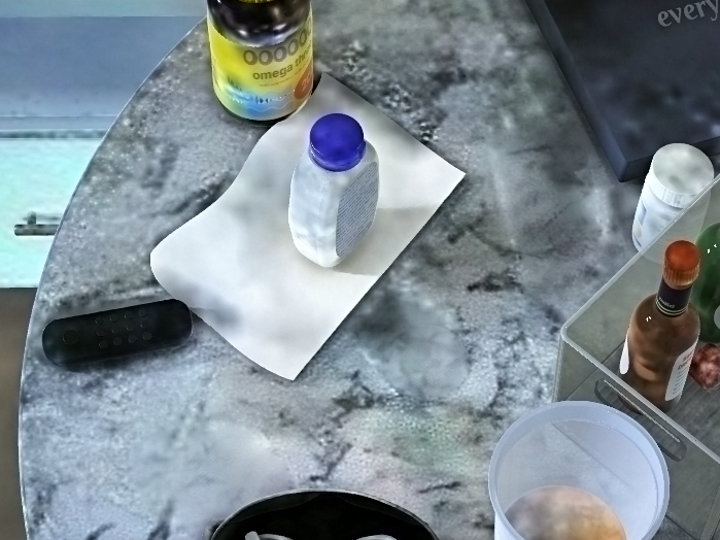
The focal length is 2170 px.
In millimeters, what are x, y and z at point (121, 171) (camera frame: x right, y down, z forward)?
(-183, -75, 1664)

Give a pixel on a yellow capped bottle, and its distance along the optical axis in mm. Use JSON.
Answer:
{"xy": [281, 65], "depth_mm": 1622}

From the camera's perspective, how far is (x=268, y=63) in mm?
1614

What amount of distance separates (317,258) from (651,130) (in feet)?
0.91

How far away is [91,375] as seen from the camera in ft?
5.15

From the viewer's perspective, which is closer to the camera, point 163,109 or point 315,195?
point 315,195

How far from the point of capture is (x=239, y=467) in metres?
1.53

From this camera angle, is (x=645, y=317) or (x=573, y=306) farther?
(x=573, y=306)

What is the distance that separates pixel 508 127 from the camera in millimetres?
1691

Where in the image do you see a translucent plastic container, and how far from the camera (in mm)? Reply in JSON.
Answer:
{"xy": [552, 528], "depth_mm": 1476}

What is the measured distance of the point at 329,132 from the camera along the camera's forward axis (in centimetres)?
151.6

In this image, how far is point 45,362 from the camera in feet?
5.17

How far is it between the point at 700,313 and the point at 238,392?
1.106ft

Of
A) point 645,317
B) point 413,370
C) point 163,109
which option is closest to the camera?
point 645,317

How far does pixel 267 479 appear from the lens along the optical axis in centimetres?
152.9

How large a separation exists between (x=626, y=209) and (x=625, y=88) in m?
0.10

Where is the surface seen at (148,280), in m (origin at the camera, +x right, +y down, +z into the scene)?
(-0.157, 0.008, 1.613)

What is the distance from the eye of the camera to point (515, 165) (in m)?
1.67

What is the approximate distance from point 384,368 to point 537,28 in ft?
1.10
